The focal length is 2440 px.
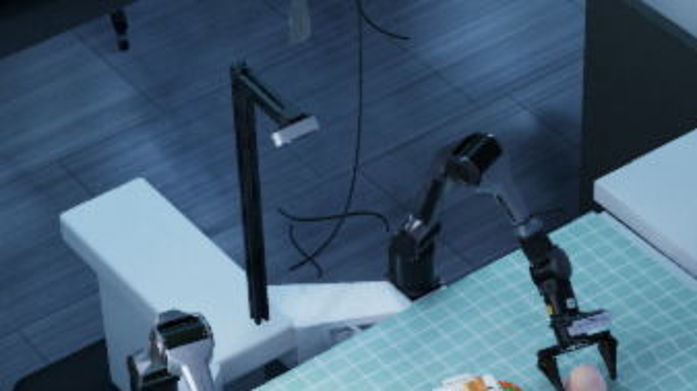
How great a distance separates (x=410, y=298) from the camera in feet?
15.54

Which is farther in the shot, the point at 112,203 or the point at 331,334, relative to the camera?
the point at 112,203

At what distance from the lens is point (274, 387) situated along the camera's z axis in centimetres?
456.4

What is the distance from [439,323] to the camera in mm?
4685

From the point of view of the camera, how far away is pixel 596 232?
487.9cm

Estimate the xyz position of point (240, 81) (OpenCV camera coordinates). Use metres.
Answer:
(-0.195, -0.206, 4.425)

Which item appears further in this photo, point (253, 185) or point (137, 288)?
point (137, 288)

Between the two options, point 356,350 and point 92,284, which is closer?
point 356,350

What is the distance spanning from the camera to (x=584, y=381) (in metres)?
4.46

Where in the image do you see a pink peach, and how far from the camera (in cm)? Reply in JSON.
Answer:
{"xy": [582, 381], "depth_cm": 445.6}

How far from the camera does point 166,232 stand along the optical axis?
16.572ft

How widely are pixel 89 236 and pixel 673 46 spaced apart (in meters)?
1.39

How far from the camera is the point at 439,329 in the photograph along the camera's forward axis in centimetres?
467.1

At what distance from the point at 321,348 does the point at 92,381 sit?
708mm

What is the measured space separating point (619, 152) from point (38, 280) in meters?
1.45

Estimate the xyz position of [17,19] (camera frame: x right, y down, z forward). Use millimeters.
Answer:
(-364, -194, 2689)

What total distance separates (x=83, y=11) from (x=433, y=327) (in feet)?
6.70

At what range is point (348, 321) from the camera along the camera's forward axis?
4.79 m
